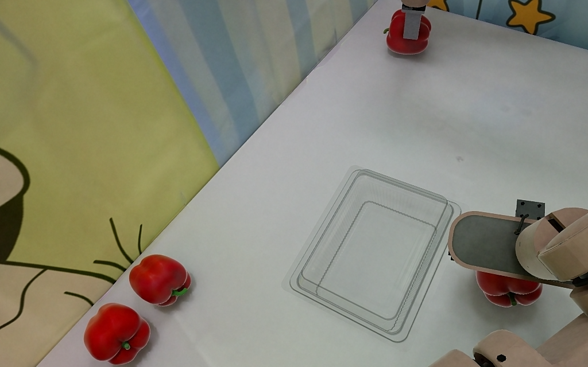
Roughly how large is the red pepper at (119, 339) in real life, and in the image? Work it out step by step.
Real span ≈ 8.1 cm
Opposite edges: (94, 316), (136, 354)
Span in the image = sqrt((136 - 94)^2 + (354 - 316)^2) = 57 px
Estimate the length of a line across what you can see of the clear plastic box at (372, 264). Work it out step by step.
Real span ≈ 20.7 cm
Opposite edges: (343, 321), (414, 185)
Span in the image = sqrt((414 - 343)^2 + (321 - 185)^2) = 153 px
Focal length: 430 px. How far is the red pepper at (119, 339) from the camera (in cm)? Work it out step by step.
Distance from the camera = focal length * real span / span in the image = 430 * 8.1 / 57 = 61.1 cm
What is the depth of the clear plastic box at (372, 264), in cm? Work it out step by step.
Distance from the camera = focal length * real span / span in the image = 430 * 20.7 / 153 = 58.2 cm
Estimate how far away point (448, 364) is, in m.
0.22
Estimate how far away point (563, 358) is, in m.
0.20
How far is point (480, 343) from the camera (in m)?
0.23
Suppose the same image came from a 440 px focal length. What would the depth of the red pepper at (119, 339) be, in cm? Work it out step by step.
Distance from the camera = focal length * real span / span in the image = 440 * 8.1 / 57 = 62.5 cm
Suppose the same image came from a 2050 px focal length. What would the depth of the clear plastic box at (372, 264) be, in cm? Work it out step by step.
Distance from the camera = focal length * real span / span in the image = 2050 * 20.7 / 153 = 277.4 cm
